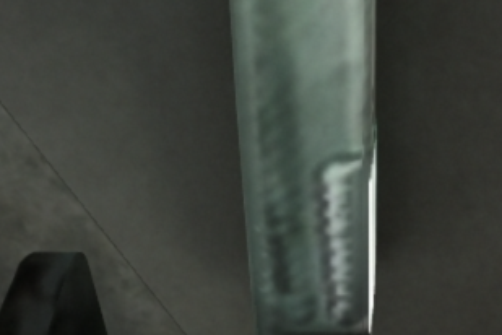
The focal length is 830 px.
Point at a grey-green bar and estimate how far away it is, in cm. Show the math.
Position in the image: (296, 127)
Edge pixels: (234, 78), (374, 78)
Span in the image = 374 - 234 = 140 px
Physical span ≈ 2.4 cm
Depth = focal length × physical span / span in the image = 830 × 2.4 / 140 = 14.2 cm
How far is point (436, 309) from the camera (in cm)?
21.4
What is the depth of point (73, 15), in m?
0.181
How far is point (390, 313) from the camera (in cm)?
21.5
